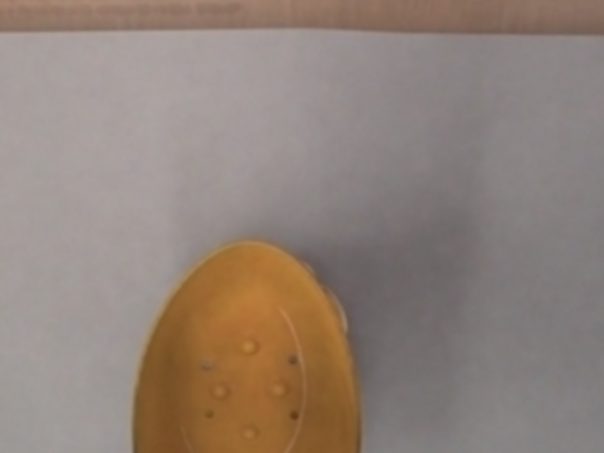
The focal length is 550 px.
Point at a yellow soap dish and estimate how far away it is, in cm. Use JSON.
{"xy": [250, 317], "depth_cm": 19.6}
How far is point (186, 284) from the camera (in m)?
0.17
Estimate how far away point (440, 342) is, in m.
0.25
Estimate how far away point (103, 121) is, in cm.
22.5
